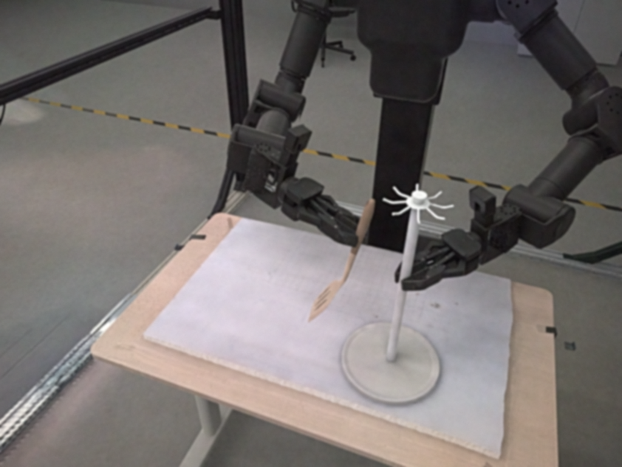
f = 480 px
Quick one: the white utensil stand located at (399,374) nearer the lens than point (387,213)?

Yep

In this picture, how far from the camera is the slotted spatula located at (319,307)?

Approx. 95.6 cm

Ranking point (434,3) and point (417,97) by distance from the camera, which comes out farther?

Point (417,97)

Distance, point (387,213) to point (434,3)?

Approx. 73.2 cm

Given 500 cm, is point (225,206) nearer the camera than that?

Yep

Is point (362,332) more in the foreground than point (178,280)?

Yep

